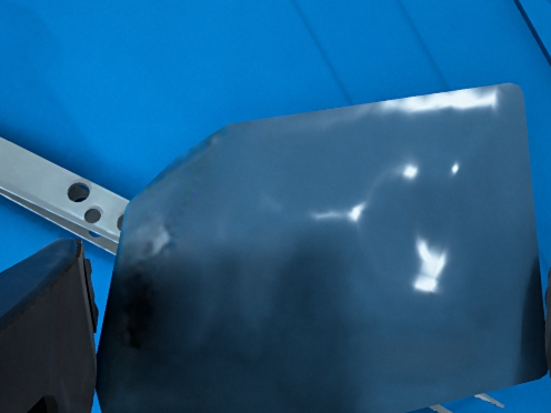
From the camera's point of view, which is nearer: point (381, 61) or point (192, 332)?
Looks like point (192, 332).
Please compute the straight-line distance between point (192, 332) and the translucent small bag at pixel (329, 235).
I get 2.0 cm.
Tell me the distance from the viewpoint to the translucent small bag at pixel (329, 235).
10.1 cm, roughly.
